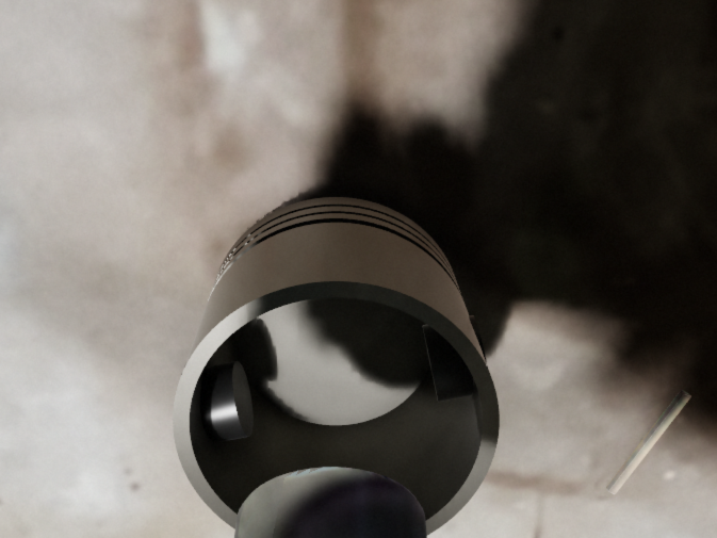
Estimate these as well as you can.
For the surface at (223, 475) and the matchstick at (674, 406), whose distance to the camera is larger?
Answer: matchstick at (674, 406)
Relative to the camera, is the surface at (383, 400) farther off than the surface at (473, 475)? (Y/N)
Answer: Y
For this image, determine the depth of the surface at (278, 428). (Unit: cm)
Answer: 18.4
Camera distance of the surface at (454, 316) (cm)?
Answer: 14.4
